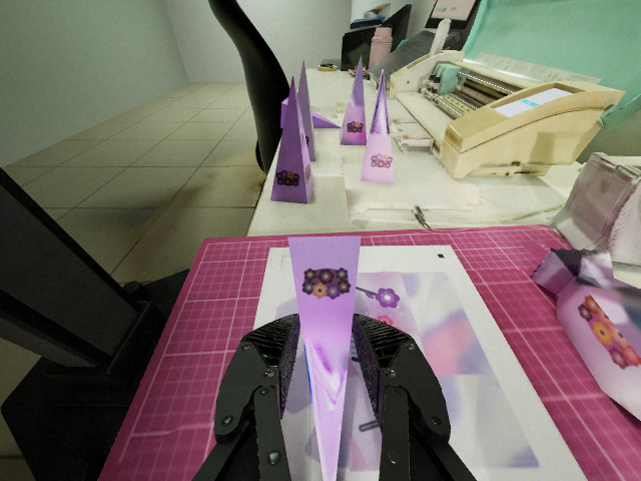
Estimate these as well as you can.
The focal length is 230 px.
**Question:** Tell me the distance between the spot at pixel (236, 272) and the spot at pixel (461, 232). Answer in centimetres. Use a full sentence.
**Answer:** As the crow flies, the spot at pixel (236, 272) to the spot at pixel (461, 232) is 27.8 centimetres.

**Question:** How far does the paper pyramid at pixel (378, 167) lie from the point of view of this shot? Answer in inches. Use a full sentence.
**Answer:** Looking through the camera, the paper pyramid at pixel (378, 167) is about 14.7 inches away.

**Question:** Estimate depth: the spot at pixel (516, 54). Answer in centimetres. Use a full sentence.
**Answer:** The z-distance from the camera to the spot at pixel (516, 54) is 53.3 centimetres.

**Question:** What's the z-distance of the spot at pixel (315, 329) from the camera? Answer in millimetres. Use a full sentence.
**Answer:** Along the camera's viewing axis, the spot at pixel (315, 329) is 149 millimetres out.

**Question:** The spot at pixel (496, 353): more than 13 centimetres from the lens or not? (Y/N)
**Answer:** Y

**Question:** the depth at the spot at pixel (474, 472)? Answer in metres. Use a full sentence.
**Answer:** The camera is separated from the spot at pixel (474, 472) by 0.136 metres.

